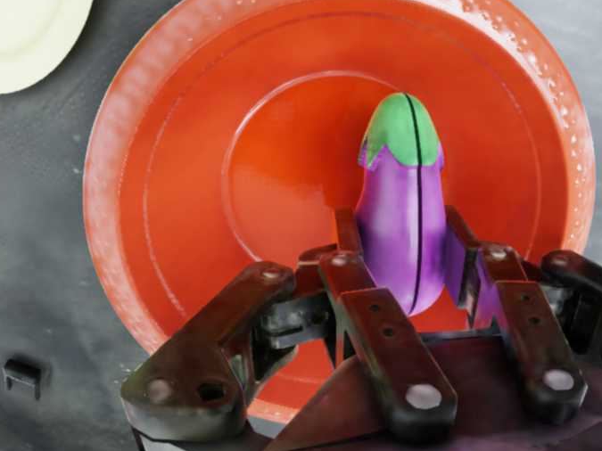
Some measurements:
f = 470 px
Q: Verify: the surface at (190, 55) has smaller depth from the camera than the black clip at (29, 374).
A: Yes
Q: Verify: the surface at (154, 182) has smaller depth from the camera than the surface at (322, 395).
A: No
Q: Verify: the surface at (76, 6) has smaller depth from the camera than the surface at (314, 246).
A: Yes
Q: Report the depth value at the surface at (152, 320). (Unit: cm)
A: 15.7
Q: Is distance camera to the surface at (83, 75) smaller than 39 centimetres?
A: Yes
Q: What's the distance between the surface at (76, 6) and the black clip at (29, 374)? (Unit: cm)
A: 19.7
